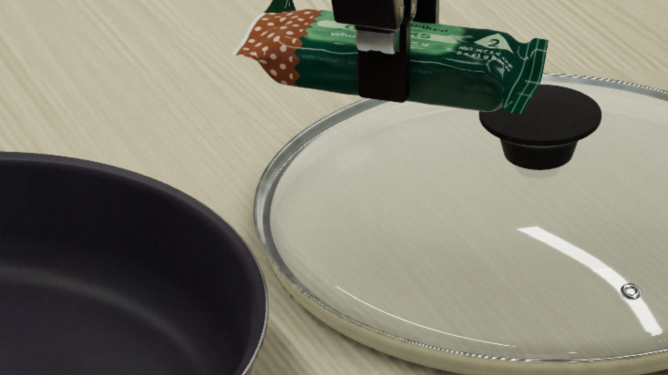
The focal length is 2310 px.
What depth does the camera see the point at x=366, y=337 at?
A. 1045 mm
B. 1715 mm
A. 1045 mm

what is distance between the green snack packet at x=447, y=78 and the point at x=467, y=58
12 mm

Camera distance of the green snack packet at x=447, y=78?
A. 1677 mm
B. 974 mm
B. 974 mm

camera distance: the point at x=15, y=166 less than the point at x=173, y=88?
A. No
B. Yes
B. Yes

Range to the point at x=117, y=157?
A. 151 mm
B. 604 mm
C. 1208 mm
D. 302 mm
C. 1208 mm

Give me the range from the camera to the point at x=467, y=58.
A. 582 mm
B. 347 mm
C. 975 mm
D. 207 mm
C. 975 mm

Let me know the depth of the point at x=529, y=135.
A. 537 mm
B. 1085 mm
B. 1085 mm

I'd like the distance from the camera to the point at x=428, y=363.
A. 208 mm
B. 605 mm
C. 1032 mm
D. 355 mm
C. 1032 mm

